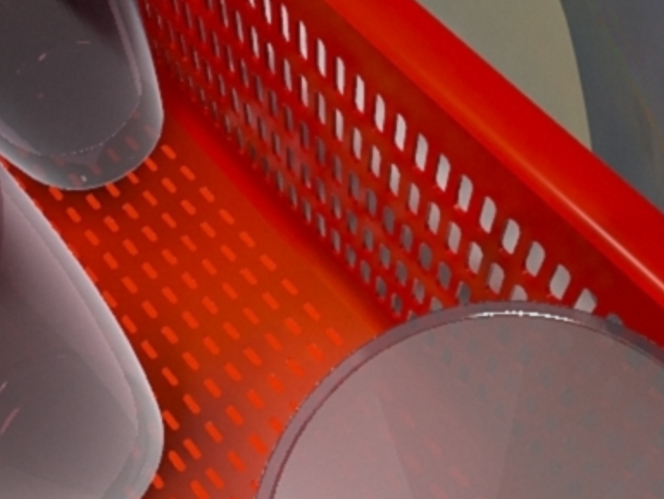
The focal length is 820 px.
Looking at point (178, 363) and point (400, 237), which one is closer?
point (400, 237)

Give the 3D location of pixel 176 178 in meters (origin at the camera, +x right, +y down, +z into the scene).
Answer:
(-0.054, -0.025, 0.299)

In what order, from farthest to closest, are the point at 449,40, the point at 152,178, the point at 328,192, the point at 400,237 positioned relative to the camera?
the point at 152,178 → the point at 328,192 → the point at 400,237 → the point at 449,40

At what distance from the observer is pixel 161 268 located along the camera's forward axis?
28.2cm

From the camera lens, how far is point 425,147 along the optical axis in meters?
0.298

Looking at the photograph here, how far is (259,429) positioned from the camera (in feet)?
0.824

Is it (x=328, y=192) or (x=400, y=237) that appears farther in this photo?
(x=328, y=192)

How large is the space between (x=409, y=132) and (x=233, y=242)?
11.2 centimetres

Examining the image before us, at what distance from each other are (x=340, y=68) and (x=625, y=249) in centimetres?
19.1

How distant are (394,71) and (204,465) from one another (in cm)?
13.4

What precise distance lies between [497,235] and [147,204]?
0.505ft

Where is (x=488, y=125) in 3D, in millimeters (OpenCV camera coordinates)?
(32, -26, 167)

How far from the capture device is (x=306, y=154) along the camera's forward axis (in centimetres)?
24.1

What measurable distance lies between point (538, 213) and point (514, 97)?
26 millimetres

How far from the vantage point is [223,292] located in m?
0.275

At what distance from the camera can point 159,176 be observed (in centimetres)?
30.0

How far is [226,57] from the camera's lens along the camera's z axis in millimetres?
255

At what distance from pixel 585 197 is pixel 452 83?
0.038 m

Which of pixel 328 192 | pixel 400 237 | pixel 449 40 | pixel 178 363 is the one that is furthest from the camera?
pixel 178 363

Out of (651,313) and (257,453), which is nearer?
(651,313)

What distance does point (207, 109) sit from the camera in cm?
29.2

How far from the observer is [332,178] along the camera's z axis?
0.772 ft

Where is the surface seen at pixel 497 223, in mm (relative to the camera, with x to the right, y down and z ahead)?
(36, -6, 175)
